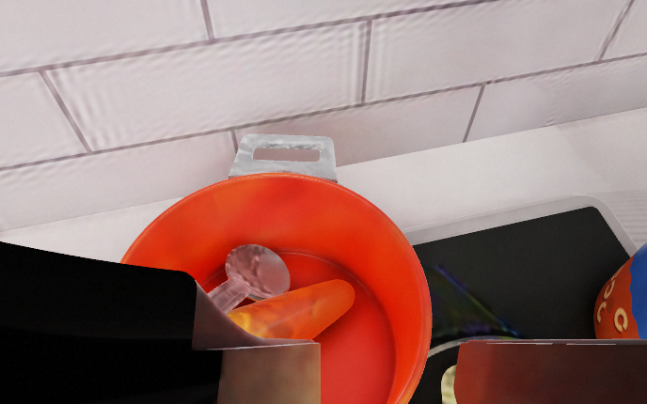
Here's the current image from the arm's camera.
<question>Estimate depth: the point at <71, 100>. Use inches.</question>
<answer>6.2</answer>
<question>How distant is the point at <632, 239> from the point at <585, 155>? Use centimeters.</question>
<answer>4.3</answer>
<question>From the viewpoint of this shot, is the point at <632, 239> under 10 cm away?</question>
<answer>no</answer>
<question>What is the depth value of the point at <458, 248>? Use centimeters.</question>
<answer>18.5</answer>
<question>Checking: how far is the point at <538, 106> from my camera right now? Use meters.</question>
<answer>0.217</answer>
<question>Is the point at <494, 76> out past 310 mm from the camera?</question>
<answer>no</answer>
